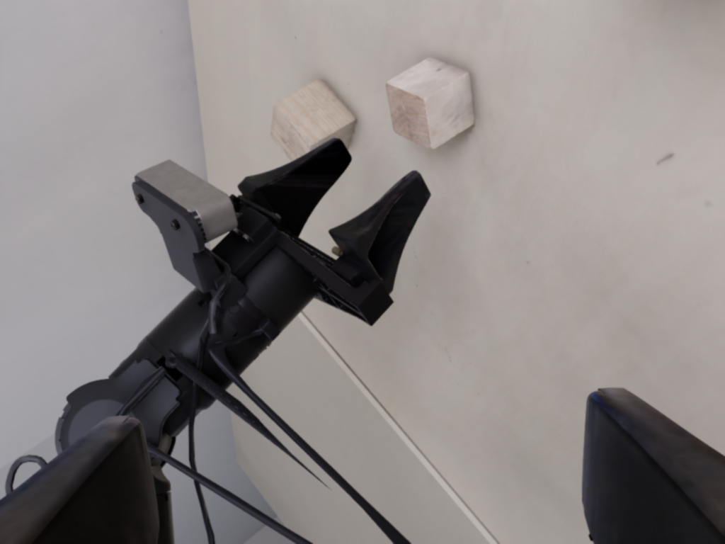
Between the wooden cube at 421,112 and pixel 61,51, the object deeper in the scene is pixel 61,51.
The distance from the camera to pixel 139,510 is 0.116 m.
Depth comparison of pixel 342,519 and pixel 140,133: the farther is pixel 342,519.
The Euclidean distance from the wooden cube at 421,112 to pixel 626,484 measures 0.399 m.
